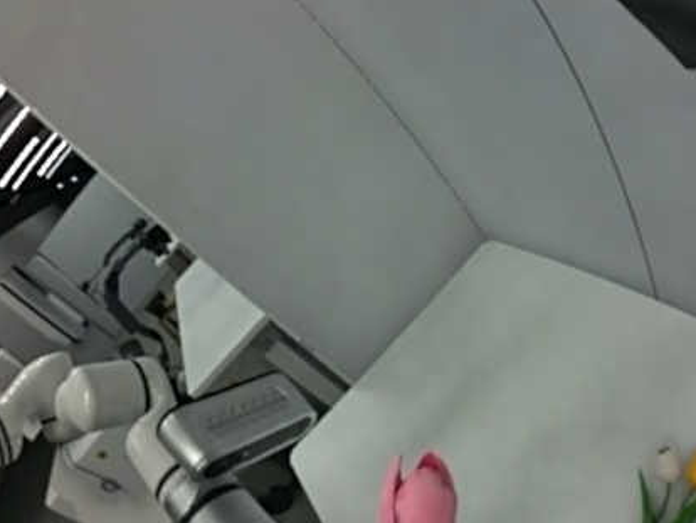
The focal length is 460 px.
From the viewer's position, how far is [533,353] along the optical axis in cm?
65.8

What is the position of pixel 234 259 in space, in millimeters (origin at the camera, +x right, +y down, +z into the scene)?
(-184, -5, 737)

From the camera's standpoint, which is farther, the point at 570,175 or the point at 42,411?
the point at 570,175

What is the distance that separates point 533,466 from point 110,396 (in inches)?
20.08

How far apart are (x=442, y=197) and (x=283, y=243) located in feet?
1.05

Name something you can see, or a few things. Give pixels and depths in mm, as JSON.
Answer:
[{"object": "orange-yellow tulip", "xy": [695, 475], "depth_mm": 352}]

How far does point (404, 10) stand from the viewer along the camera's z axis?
1.727 feet

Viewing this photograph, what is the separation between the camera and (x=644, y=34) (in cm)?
30.5

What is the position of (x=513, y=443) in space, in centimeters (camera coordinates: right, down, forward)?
(23.3, 24.4, 57.4)

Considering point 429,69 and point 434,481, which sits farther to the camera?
point 429,69

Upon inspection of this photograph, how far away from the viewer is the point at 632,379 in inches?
20.36

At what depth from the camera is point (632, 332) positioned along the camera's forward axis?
564mm

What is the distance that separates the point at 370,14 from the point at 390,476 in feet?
1.96

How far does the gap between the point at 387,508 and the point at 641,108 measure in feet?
1.39

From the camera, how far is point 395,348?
0.88 meters

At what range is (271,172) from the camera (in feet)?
2.39

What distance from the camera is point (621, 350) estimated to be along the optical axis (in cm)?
55.8

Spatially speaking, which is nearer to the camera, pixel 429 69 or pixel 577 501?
pixel 577 501
